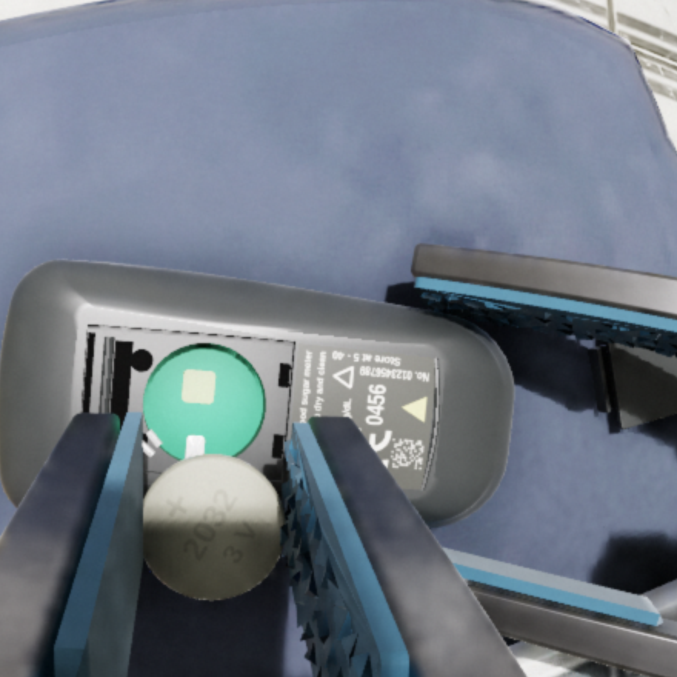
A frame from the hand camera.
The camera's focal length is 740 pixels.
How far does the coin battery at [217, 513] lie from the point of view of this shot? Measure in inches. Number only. 3.7
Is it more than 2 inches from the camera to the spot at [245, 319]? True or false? True.
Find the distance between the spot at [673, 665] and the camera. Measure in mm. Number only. 103
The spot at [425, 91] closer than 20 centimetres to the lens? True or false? True.
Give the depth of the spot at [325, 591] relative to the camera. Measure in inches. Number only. 2.6
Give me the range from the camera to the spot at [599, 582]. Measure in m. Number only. 0.160
